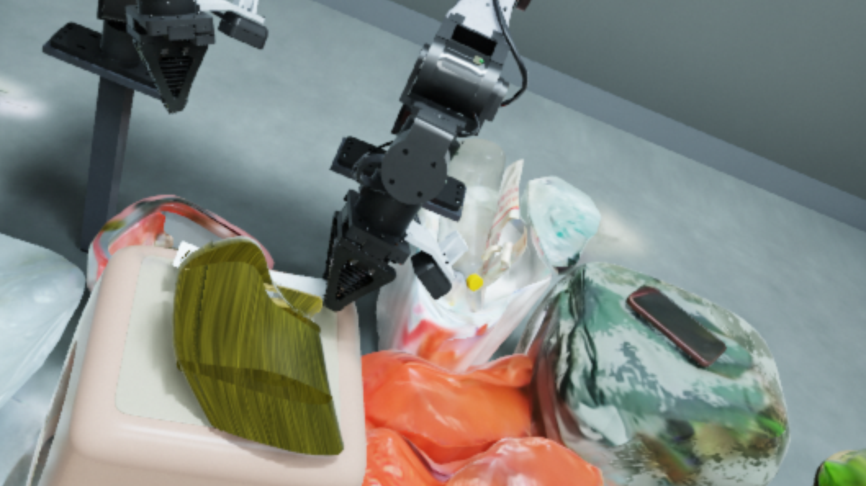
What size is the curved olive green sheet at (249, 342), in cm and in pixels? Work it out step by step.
Physical size ≈ 18.7 cm
Edges: (234, 237), (265, 444)
Size in the image = √((265 - 234)² + (444 - 237)²) = 209 px
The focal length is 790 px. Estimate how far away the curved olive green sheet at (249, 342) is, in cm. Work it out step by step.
Depth = focal length · physical size / size in the image = 790 · 18.7 / 209 = 70.7 cm
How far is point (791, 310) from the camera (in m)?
2.051
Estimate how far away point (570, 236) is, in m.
1.305
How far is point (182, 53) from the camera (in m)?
0.794
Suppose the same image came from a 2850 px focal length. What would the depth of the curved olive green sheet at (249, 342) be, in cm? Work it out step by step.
Depth = focal length · physical size / size in the image = 2850 · 18.7 / 209 = 255.0 cm
